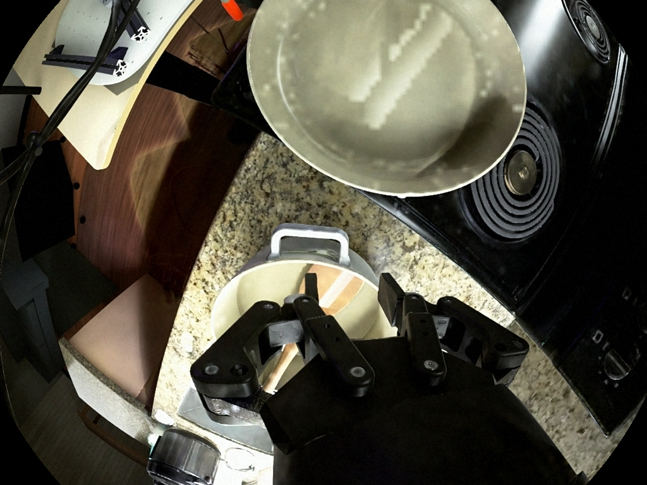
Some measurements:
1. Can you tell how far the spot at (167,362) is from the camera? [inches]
18.9 inches
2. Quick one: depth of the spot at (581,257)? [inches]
9.9 inches
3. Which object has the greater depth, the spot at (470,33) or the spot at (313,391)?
The spot at (470,33)
